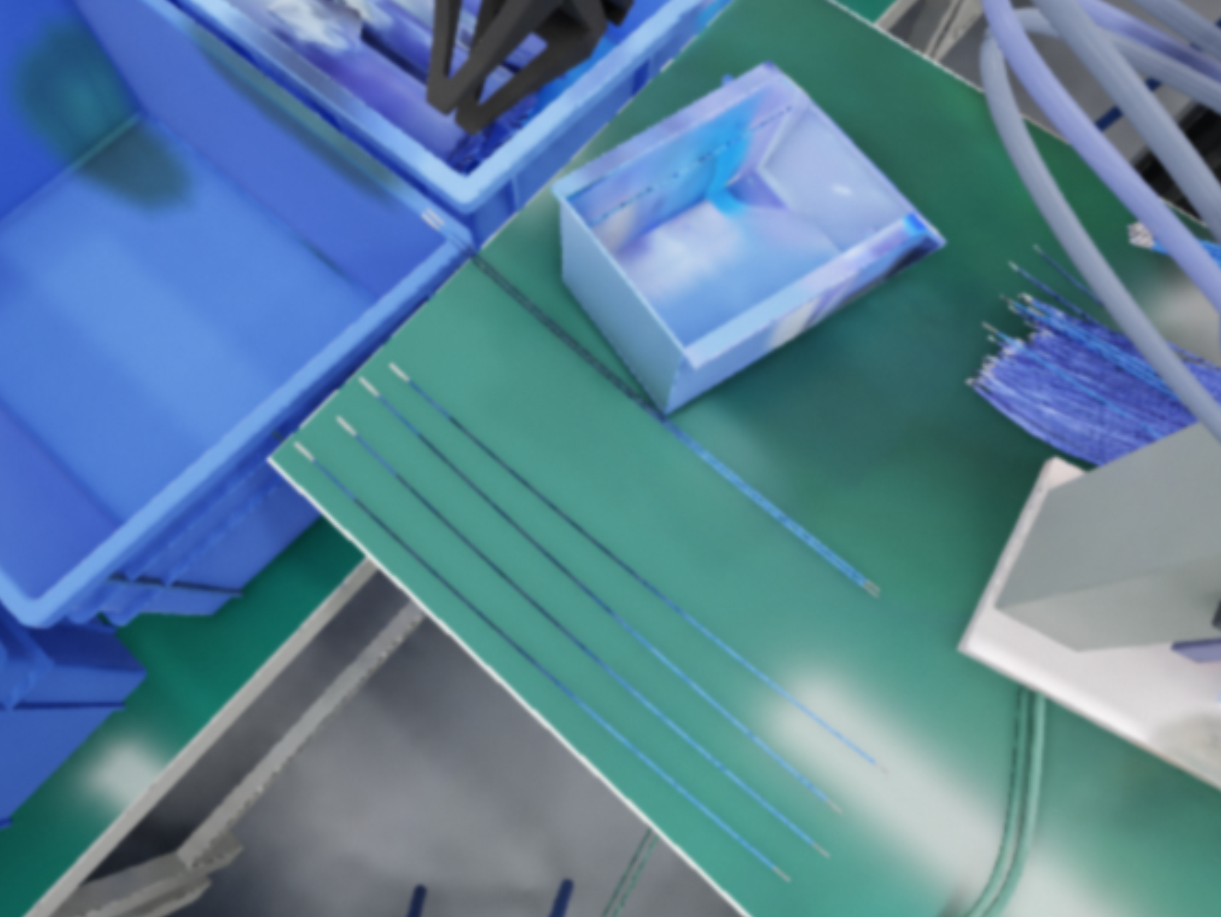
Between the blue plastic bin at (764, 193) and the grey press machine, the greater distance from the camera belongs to the blue plastic bin.
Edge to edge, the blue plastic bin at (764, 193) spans 19 cm.
